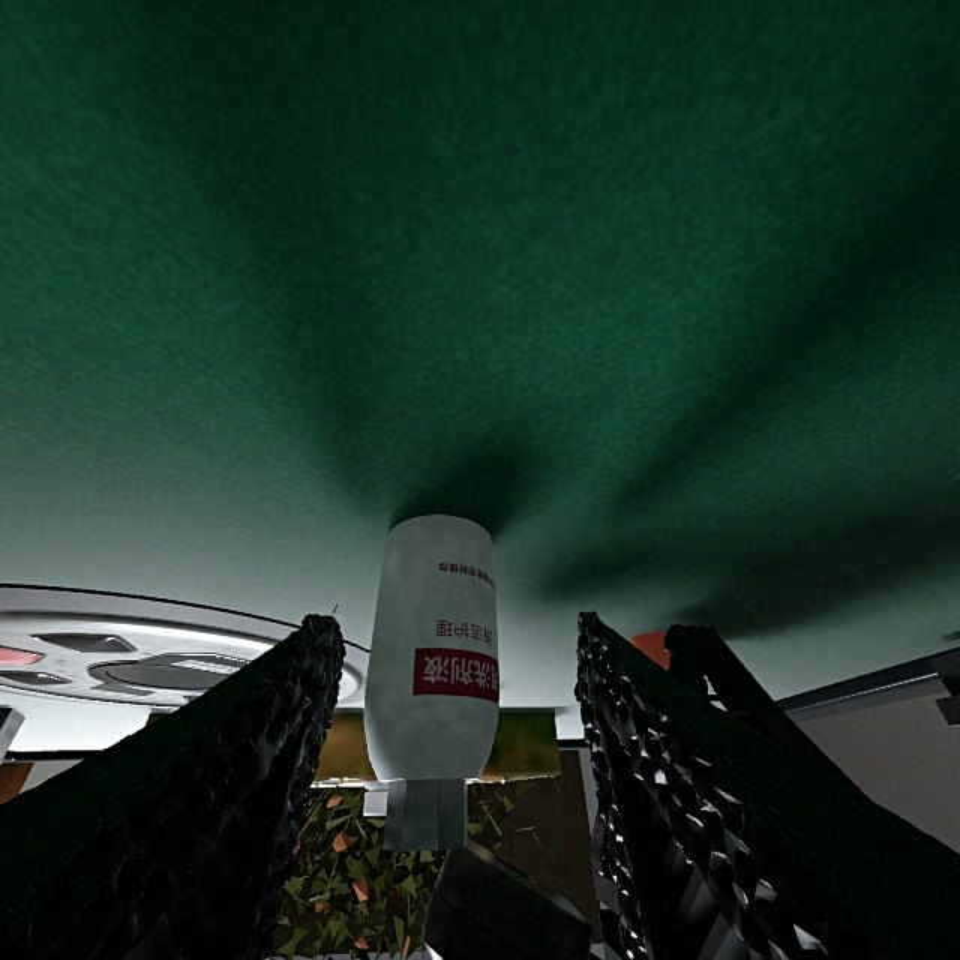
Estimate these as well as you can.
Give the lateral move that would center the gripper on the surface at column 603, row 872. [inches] right by 2.0 inches
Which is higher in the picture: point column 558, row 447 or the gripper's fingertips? point column 558, row 447
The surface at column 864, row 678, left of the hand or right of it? right
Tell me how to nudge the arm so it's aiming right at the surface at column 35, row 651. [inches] left by 7.1 inches, down by 2.5 inches
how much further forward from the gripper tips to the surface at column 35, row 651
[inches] around 2.4 inches
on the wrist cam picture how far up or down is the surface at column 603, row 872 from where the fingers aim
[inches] down by 4.9 inches
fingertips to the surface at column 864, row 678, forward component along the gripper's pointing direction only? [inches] around 4.2 inches
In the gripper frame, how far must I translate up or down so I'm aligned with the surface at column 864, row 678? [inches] down by 5.6 inches
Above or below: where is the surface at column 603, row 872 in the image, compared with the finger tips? below
